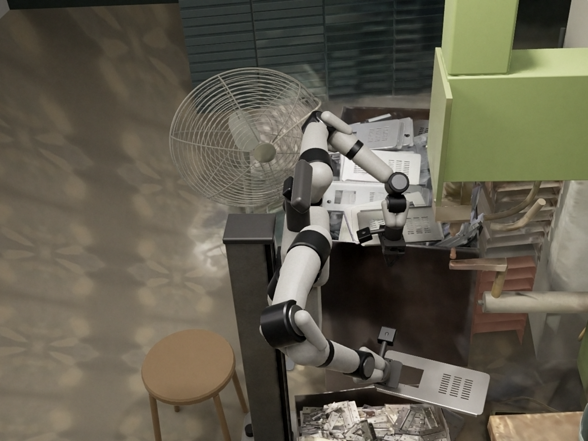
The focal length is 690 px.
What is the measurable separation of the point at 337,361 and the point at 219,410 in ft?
3.363

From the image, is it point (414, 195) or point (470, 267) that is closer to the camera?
point (470, 267)

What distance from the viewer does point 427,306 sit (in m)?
2.420

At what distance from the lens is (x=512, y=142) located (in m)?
1.616

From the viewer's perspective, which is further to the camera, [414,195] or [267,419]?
[414,195]

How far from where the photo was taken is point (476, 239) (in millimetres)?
2271

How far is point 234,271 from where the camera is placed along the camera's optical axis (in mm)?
1774

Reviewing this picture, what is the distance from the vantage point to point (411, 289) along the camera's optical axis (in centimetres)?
238.2

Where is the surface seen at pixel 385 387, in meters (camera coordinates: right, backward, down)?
(0.235, -1.768, 0.428)

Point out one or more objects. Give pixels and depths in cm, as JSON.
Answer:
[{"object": "stool", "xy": [193, 364], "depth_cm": 240.4}, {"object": "vented panel", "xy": [364, 132], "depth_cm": 265.8}, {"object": "grey wire floor fan", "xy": [247, 137], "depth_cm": 288.7}, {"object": "silver perforated panel", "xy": [434, 234], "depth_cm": 228.0}]

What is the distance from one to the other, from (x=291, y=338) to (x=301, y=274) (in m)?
0.153

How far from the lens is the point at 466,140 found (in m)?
1.621

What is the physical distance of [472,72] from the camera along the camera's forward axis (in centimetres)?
152.1

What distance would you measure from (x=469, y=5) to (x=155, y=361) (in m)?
1.615

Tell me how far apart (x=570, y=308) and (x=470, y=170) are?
1.911 ft

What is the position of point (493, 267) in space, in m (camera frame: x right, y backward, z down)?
(0.550, -1.905, 0.129)

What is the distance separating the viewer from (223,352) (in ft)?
8.016

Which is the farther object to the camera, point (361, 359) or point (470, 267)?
point (470, 267)
